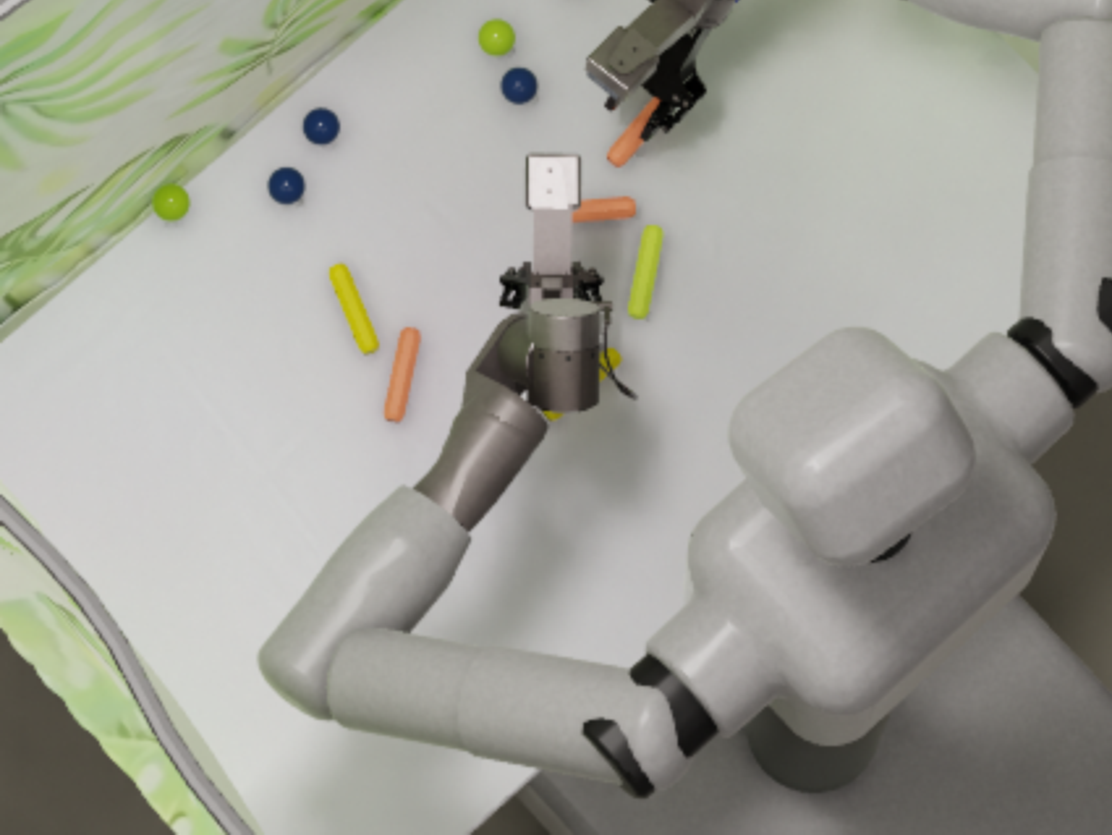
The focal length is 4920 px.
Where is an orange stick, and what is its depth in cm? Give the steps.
Position in the image: (406, 336)
Opposite edges: (392, 421), (412, 327)
Span in pixels = √((412 − 392)² + (421 − 327)²) = 96 px
Real span ≈ 8.5 cm
Distance from the camera = focal length × real span / span in pixels = 4920 × 8.5 / 96 = 435.6 cm
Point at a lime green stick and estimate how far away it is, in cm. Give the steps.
Position in the image: (652, 239)
Opposite edges: (636, 319), (654, 225)
Span in pixels = √((654 − 636)² + (319 − 225)²) = 96 px
Real span ≈ 8.6 cm
Distance from the camera = focal length × real span / span in pixels = 4920 × 8.6 / 96 = 440.8 cm
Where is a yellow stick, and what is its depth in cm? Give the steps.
Position in the image: (341, 284)
Opposite edges: (335, 264), (372, 353)
Span in pixels = √((372 − 335)² + (353 − 264)²) = 96 px
Real span ≈ 8.6 cm
Distance from the camera = focal length × real span / span in pixels = 4920 × 8.6 / 96 = 440.8 cm
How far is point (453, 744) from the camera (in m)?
3.88
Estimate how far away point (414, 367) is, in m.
4.33
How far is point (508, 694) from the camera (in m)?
3.84
